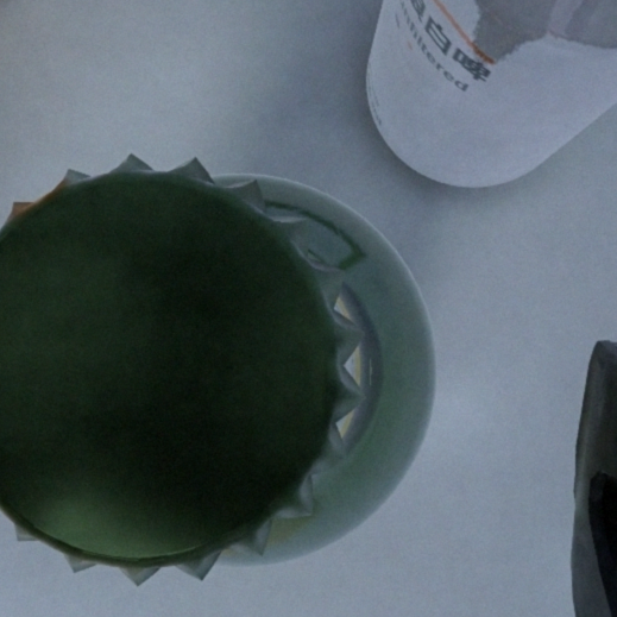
The photo places the point at (288, 328) at a depth of 6.8 cm.
The photo places the point at (115, 339) at a depth of 6.7 cm.
The photo places the point at (246, 512) at a depth of 6.7 cm.
The photo places the point at (391, 0) at a depth of 24.3 cm.
The photo places the point at (441, 162) at a depth of 29.7 cm.
The photo places the point at (375, 119) at a depth of 32.0 cm.
From the viewpoint of this photo, the point at (578, 571) is 8.1 cm away.
